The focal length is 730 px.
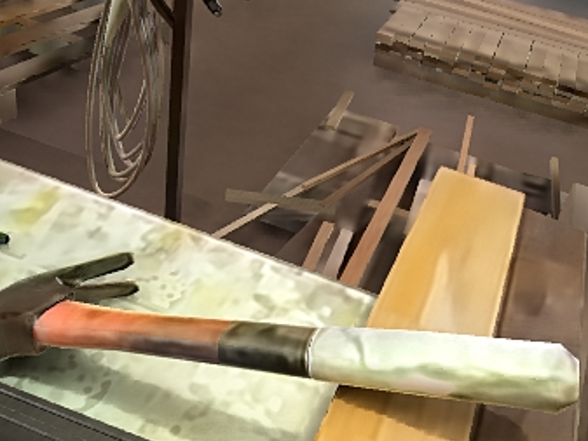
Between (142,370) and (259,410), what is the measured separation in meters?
0.066

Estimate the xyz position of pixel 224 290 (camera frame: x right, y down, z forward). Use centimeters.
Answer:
(-4.3, 4.3, 44.8)

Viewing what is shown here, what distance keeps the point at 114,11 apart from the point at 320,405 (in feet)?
1.931

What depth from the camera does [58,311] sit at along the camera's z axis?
357 millimetres

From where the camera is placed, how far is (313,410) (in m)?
0.378

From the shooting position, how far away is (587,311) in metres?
0.529

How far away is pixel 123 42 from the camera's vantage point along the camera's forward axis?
2.847ft

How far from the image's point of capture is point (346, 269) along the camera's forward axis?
164.9cm

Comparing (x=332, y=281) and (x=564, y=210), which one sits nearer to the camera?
(x=332, y=281)

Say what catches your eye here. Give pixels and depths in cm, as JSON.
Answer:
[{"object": "hammer", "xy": [309, 352], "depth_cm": 30.6}]

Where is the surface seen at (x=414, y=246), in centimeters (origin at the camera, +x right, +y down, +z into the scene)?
(6.9, 1.5, 41.3)

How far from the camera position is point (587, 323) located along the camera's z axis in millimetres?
517

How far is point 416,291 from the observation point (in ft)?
1.239

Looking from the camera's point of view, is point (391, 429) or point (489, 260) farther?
point (489, 260)

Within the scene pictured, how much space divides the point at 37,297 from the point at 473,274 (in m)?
0.231

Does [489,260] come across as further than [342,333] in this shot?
Yes

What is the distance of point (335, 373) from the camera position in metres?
0.301

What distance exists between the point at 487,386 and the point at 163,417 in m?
0.164
